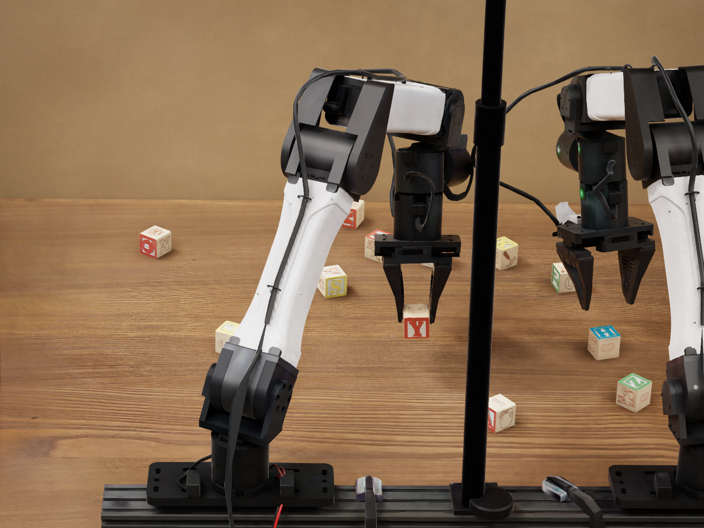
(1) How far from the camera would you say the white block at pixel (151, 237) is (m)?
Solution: 2.91 m
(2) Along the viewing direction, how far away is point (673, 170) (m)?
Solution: 2.39 m
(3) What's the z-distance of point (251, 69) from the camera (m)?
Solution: 2.99 m
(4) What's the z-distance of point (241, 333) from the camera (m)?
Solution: 2.34 m
